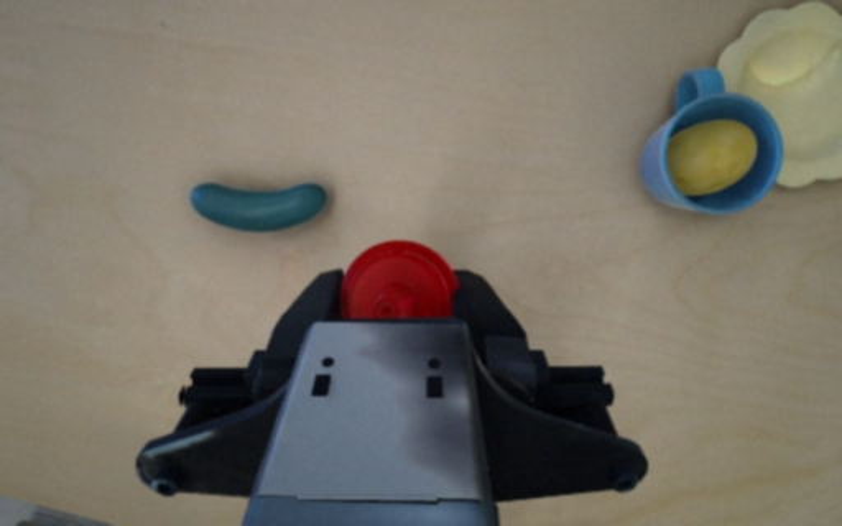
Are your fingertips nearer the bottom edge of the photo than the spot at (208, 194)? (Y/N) Y
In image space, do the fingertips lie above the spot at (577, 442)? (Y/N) Y
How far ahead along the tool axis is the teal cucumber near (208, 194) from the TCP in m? 0.112
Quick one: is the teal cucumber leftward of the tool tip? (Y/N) Y
